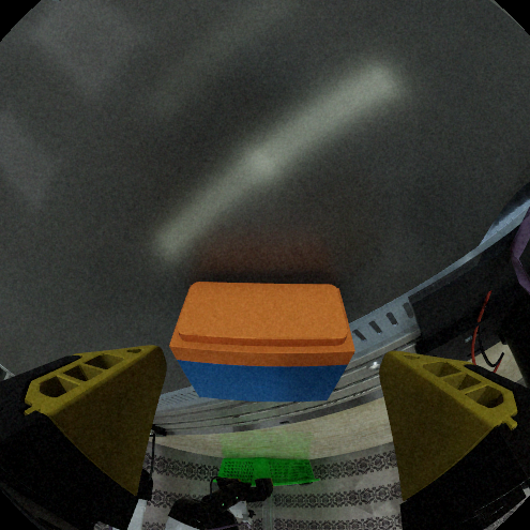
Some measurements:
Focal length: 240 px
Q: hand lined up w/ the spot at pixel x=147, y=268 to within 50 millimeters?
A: No
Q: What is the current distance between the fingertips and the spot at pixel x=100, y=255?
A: Around 90 millimeters
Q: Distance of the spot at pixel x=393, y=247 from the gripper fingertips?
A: Around 70 millimeters
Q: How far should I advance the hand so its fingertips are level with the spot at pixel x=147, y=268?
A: Around 19 millimeters
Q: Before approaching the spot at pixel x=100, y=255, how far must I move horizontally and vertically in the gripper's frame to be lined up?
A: 77 millimeters to the left, then 45 millimeters up
